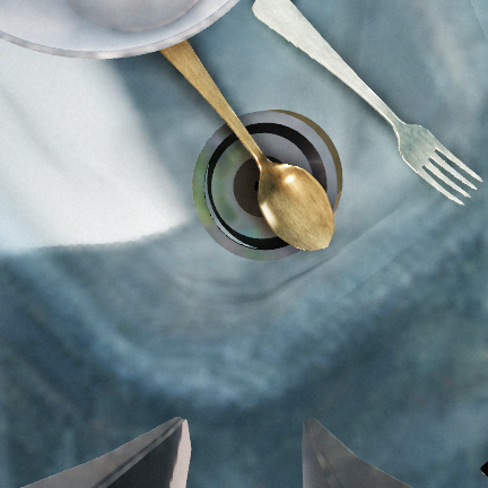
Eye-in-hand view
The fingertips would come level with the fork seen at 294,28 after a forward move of 240 mm.
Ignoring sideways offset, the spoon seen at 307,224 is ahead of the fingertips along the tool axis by 202 mm.
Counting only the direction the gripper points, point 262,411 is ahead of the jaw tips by 117 mm.
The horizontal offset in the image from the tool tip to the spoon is 25 mm right.
